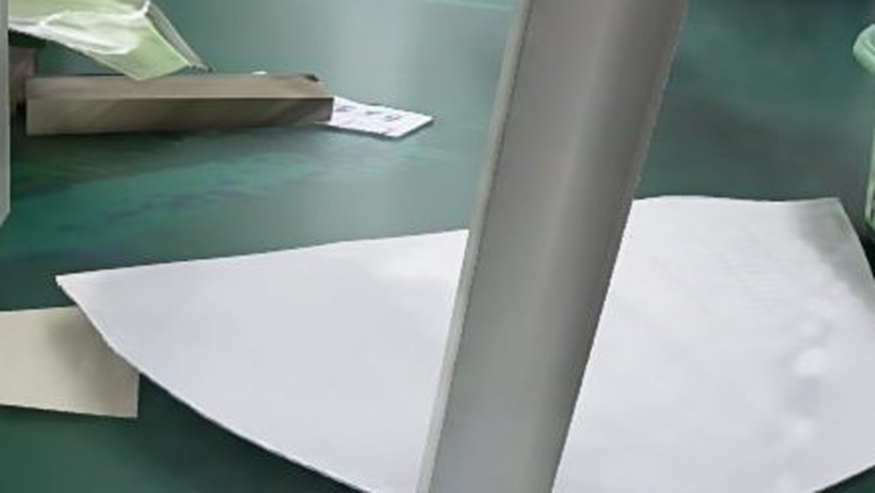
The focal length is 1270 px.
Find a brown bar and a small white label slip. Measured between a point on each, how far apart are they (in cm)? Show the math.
Brown bar: pixel (136, 100), depth: about 59.9 cm
Small white label slip: pixel (353, 110), depth: about 65.3 cm
Gap across the image: about 10.7 cm
Depth gap = 65.3 - 59.9 = 5.4 cm
Distance = sqrt(gap across the image^2 + depth gap^2) = sqrt(10.7^2 + 5.4^2) = 12.0 cm
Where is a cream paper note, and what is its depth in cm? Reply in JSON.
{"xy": [84, 376], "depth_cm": 42.6}
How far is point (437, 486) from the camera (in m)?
0.309
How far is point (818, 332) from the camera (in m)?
0.494
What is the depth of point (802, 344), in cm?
48.6
